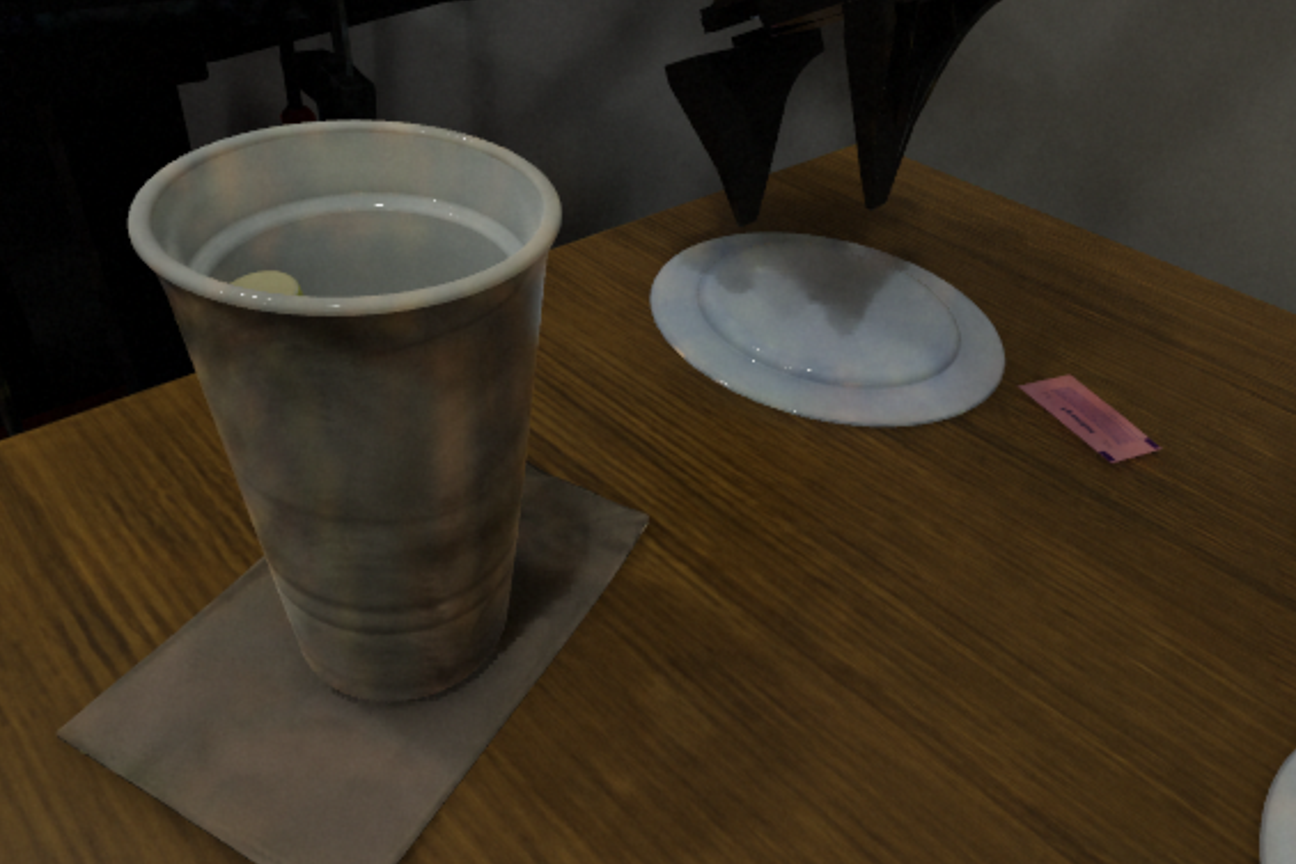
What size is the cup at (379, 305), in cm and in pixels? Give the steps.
Physical size ≈ 14.4 cm
Edge pixels: (304, 123), (506, 608)
Apparent size = √((506 − 304)² + (608 − 123)²) = 525 px
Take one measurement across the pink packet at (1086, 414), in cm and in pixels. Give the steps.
Physical size ≈ 5.8 cm
Edge pixels: (1045, 380), (1136, 455)
Apparent size = √((1136 − 1045)² + (455 − 380)²) = 118 px
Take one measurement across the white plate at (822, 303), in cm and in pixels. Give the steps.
Physical size ≈ 18.5 cm
Edge pixels: (651, 294), (1004, 365)
Apparent size = √((1004 − 651)² + (365 − 294)²) = 360 px
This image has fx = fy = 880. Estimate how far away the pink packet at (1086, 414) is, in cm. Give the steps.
Depth = focal length × physical size / apparent size = 880 × 5.8 / 118 = 43.3 cm
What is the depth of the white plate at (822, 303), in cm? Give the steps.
Depth = focal length × physical size / apparent size = 880 × 18.5 / 360 = 45.2 cm
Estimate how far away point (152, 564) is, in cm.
29.3
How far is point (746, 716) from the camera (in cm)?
27.3
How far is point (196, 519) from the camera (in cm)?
31.1
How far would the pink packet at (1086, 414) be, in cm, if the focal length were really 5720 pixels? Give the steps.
Depth = focal length × physical size / apparent size = 5720 × 5.8 / 118 = 281.2 cm
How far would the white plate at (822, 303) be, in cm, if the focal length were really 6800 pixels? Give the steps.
Depth = focal length × physical size / apparent size = 6800 × 18.5 / 360 = 349.4 cm
